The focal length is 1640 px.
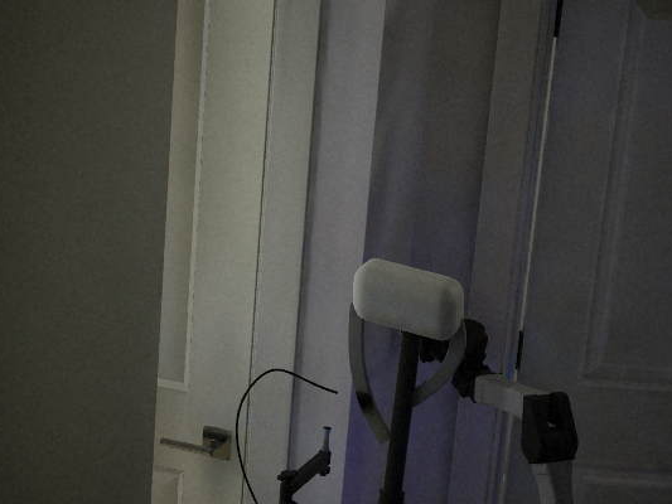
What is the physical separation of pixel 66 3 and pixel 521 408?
1574mm

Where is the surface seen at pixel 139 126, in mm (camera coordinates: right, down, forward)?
(-254, -162, 2118)

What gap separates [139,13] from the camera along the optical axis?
6.774ft

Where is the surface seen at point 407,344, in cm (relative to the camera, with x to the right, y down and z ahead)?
(11.8, 15.3, 270.8)

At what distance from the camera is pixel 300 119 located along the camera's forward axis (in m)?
3.169

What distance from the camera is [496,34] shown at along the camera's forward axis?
3392 mm

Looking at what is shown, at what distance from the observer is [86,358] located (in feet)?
6.809

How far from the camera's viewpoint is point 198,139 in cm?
327.5

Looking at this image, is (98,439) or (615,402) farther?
(615,402)

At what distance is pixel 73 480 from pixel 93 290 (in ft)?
0.815

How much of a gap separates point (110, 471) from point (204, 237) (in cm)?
115.6

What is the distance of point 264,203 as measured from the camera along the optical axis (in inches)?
128.02

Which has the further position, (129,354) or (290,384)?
(290,384)

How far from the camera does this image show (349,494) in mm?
3386

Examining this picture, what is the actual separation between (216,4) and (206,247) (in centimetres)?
49.0

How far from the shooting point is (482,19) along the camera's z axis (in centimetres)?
339.5

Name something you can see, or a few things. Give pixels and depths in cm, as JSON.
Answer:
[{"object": "vr headset", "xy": [436, 295], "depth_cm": 262.6}]
